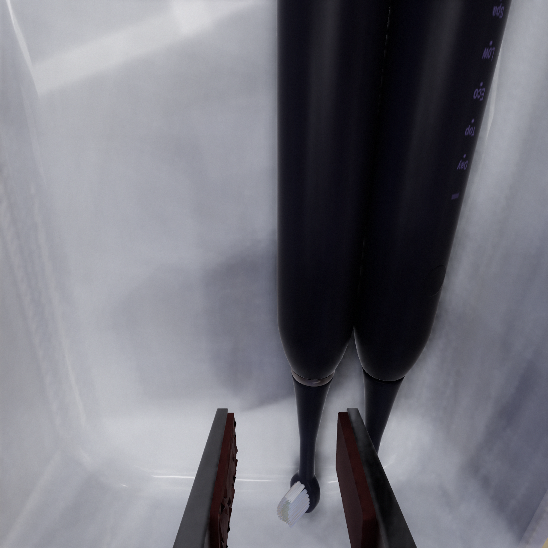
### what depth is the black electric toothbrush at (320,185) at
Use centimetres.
10.6 cm.

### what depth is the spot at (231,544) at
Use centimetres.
17.5 cm.

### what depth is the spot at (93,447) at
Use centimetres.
18.1 cm.

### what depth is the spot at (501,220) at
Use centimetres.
12.5 cm.

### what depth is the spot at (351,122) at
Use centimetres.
10.0 cm.

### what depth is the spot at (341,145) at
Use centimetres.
10.2 cm.

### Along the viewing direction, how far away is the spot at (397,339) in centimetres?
12.7 cm.

